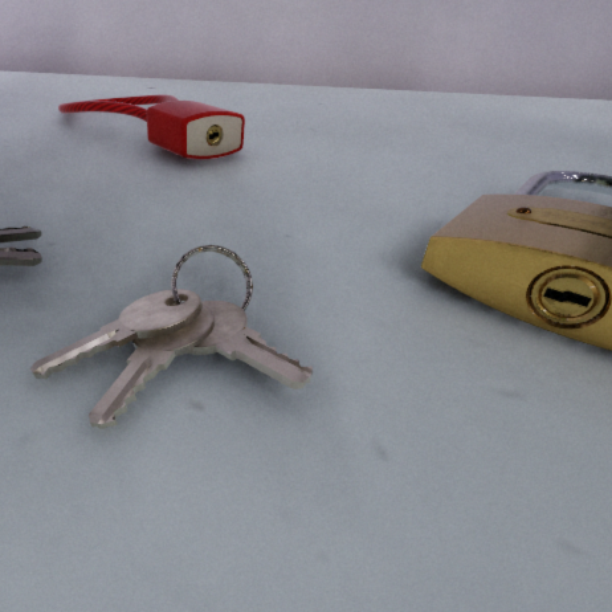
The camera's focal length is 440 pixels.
Question: Need depth of the red cable padlock at pixel (186,118) from the camera. I need it in m. Leave out the unit.
Answer: 0.170

Question: Tell me the distance between the brass padlock at pixel (570,274) and the red cable padlock at pixel (186,118). I need it in m. Leave out the unit.
Answer: 0.142

Question: Quick one: depth of the small silver keys at pixel (208,323) in m? Leave out the unit.
Answer: 0.077

Question: What depth would a depth sensor at the camera report for point (519,73) in m? Leave out the unit.
Answer: 0.561

Question: What's the depth of point (76,402) in this frame in m? Leave out the unit.
Answer: 0.063

Question: Which is the far one, the brass padlock at pixel (570,274) or point (347,415)?
Answer: brass padlock at pixel (570,274)

Question: How far from point (519,73) is the small silver keys at pixel (208,323) in m? Leave out the unit.
Answer: 0.606

